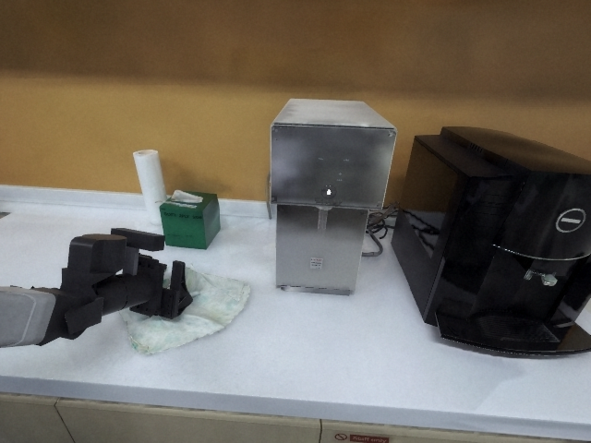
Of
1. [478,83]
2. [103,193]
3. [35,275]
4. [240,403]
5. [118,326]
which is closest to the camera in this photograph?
[240,403]

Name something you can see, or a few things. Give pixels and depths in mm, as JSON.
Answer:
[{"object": "green tissue box", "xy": [199, 217], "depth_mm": 774}, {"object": "silver water dispenser", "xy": [321, 179], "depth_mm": 463}, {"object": "white paper towel roll", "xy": [156, 192], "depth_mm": 876}, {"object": "white tissue", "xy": [186, 197], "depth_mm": 797}, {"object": "black coffee machine", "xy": [504, 227], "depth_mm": 480}]

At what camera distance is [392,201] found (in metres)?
0.978

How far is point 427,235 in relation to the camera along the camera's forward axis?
0.628m

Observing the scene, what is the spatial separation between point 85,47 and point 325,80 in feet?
2.139

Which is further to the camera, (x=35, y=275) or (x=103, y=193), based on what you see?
(x=103, y=193)

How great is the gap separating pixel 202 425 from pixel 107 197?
0.782 metres

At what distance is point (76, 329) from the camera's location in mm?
376

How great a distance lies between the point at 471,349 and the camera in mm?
570

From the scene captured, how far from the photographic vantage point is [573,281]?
523 mm

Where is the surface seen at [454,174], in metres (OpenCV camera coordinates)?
(0.274, -0.080, 0.525)

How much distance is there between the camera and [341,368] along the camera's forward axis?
0.523 metres

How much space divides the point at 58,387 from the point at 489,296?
0.774 m

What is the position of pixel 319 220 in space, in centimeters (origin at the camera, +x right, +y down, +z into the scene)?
(4.3, -0.2, 53.1)

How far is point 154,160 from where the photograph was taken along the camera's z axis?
842mm

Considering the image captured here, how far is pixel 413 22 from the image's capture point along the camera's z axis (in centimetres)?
75.3

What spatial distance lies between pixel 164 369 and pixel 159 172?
55.2 centimetres

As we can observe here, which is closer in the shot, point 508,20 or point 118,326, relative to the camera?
point 118,326
